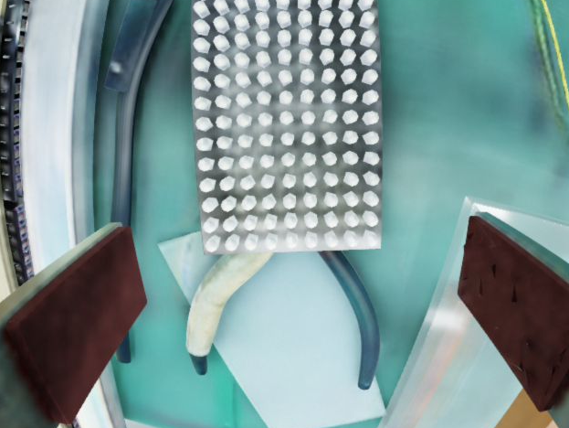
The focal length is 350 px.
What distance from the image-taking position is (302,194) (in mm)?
129

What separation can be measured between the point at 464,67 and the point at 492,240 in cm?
8.9

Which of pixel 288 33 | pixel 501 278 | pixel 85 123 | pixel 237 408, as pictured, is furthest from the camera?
pixel 237 408

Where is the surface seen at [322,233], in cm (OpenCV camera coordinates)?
(1.4, 0.7, 13.1)

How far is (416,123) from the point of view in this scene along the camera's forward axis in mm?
129

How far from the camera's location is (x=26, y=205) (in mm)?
136

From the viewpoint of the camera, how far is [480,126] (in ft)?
0.413

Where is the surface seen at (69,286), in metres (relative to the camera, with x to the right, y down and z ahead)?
(-0.038, 0.011, 0.053)

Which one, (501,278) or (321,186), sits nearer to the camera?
(501,278)

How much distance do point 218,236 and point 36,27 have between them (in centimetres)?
11.9

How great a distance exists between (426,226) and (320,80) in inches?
2.93

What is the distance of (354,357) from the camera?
16.6cm

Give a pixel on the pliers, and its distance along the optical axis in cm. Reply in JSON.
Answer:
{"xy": [229, 275], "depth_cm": 14.1}

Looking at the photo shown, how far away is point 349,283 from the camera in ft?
0.470

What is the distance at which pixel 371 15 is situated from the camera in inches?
4.21

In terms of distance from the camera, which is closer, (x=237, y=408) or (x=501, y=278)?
(x=501, y=278)

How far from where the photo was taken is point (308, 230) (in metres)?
0.131

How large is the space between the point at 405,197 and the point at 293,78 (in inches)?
2.56
